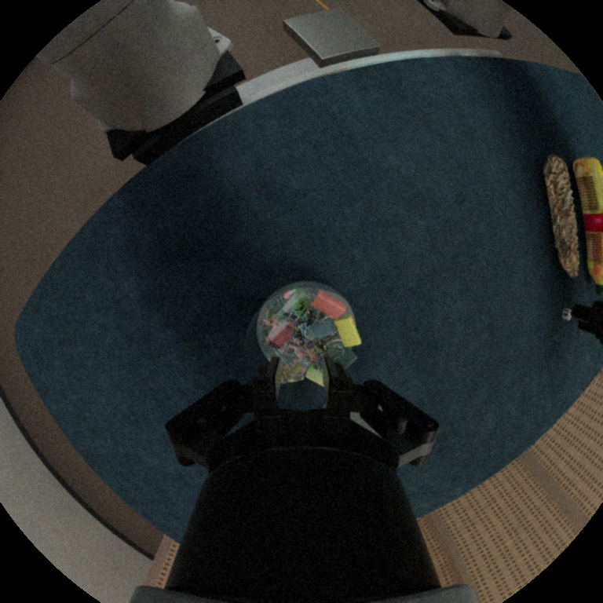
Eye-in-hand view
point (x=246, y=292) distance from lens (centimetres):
23.6
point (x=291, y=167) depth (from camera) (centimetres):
21.3
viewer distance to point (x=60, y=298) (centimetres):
23.7
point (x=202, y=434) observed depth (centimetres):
10.5
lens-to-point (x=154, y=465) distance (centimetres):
28.8
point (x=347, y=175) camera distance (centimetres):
21.4
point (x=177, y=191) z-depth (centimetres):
21.6
